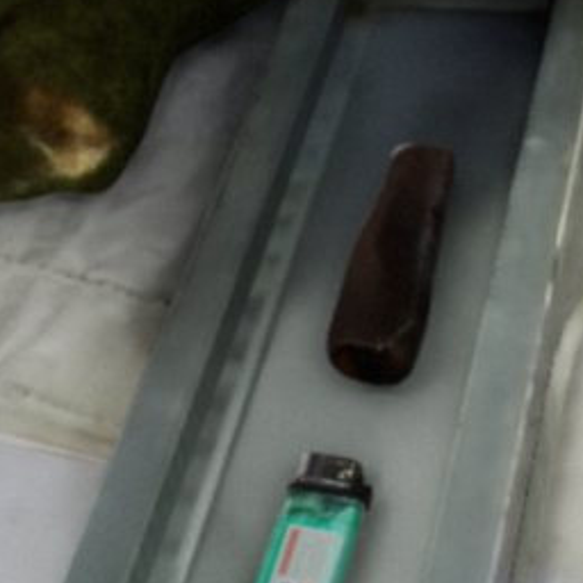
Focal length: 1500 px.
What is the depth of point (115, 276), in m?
0.57
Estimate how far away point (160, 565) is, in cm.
47.7
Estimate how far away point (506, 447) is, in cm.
45.8
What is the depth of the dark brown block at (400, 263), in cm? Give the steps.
True span ≈ 3.0 cm
Opposite edges: (351, 249), (434, 273)
Apparent span = √((434 − 351)² + (273 − 249)²) = 86 px
Depth = focal length × true span ÷ apparent span = 1500 × 3.0 ÷ 86 = 52.3 cm
